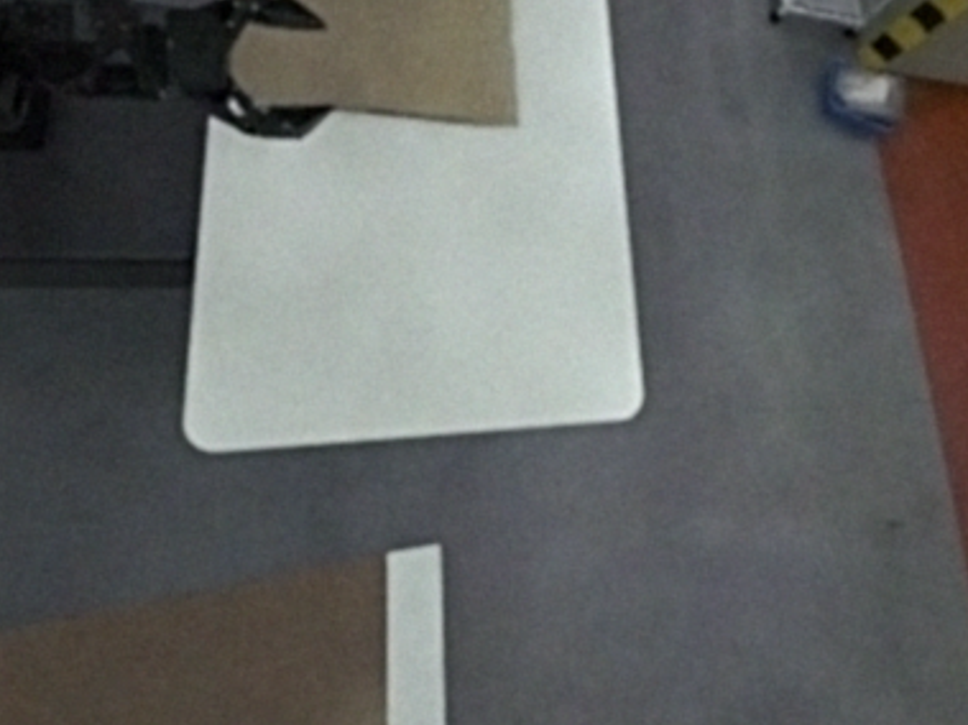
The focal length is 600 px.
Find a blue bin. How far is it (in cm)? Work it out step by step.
Position in the image: (867, 111)
Edge pixels: (822, 86), (903, 111)
Apparent size = √((903 − 822)² + (111 − 86)²) = 85 px
Real size ≈ 32.3 cm
Depth = focal length × real size / apparent size = 600 × 32.3 / 85 = 228.0 cm
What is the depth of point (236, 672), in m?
1.290
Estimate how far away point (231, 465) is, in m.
1.383
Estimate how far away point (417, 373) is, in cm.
80.6
